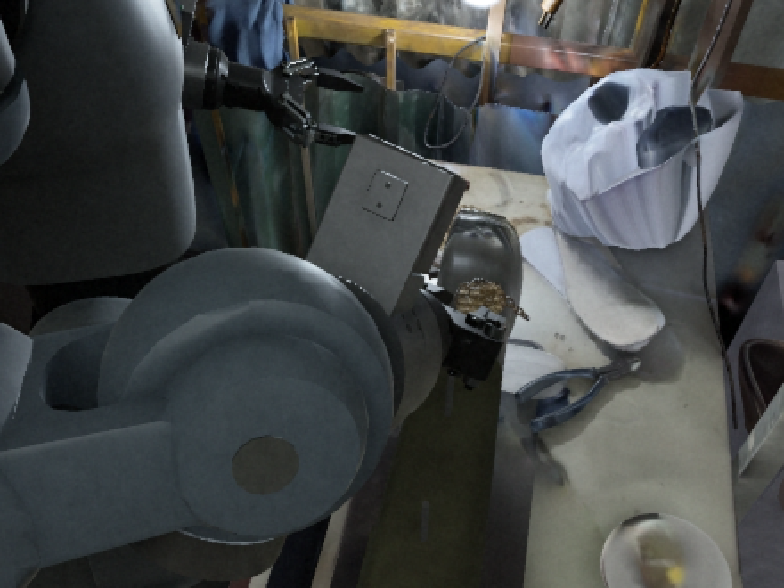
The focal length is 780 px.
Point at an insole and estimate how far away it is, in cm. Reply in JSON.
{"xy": [587, 262], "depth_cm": 100.9}
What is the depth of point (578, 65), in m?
1.045
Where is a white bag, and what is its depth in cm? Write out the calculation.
Pixel: (612, 138)
Edges: (604, 243), (661, 71)
Size in the image = √((661 - 604)² + (243 - 71)²) = 181 px
Real size ≈ 21.6 cm
Distance = focal length · real size / size in the image = 780 · 21.6 / 181 = 93.1 cm
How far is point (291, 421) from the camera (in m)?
0.221
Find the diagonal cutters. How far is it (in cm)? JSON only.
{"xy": [555, 417], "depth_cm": 84.5}
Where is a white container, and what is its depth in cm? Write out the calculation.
Pixel: (644, 553)
Edges: (602, 575), (730, 575)
Size in the image = 730 - 602 = 128 px
Real size ≈ 11.2 cm
Distance = focal length · real size / size in the image = 780 · 11.2 / 128 = 68.2 cm
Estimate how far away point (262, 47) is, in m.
1.056
